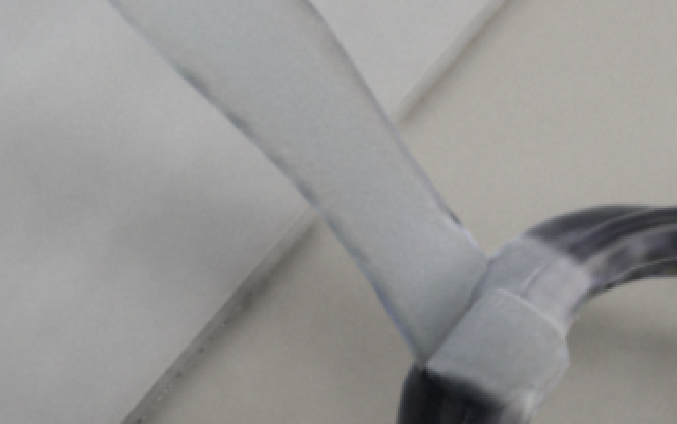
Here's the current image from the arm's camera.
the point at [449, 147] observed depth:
21.6 cm
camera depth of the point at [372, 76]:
22.1 cm
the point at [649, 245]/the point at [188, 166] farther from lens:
the point at [188, 166]
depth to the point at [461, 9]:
22.5 cm
